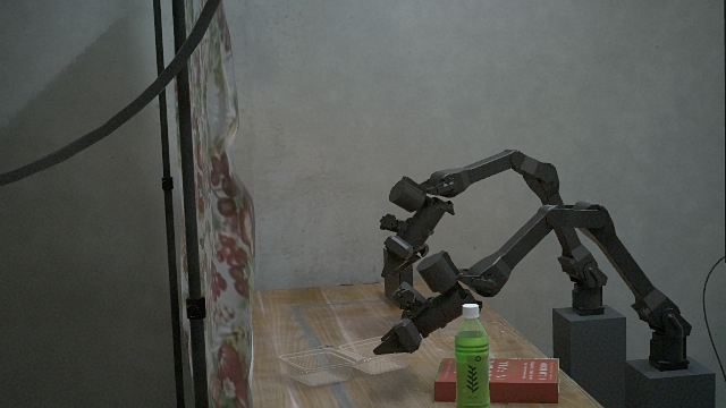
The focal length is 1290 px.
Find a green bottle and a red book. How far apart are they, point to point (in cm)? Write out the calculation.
Green bottle: at (467, 347), depth ~ 232.7 cm
Red book: at (529, 375), depth ~ 248.4 cm
Offset across the image ~ 14.9 cm
Depth offset = 248.4 - 232.7 = 15.7 cm
Distance = sqrt(offset across the image**2 + depth offset**2) = sqrt(14.9**2 + 15.7**2) = 21.6 cm
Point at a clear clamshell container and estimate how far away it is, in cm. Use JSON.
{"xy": [323, 360], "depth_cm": 272.6}
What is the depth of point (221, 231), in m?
1.879
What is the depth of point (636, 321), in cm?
370.5
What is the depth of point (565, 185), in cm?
362.4
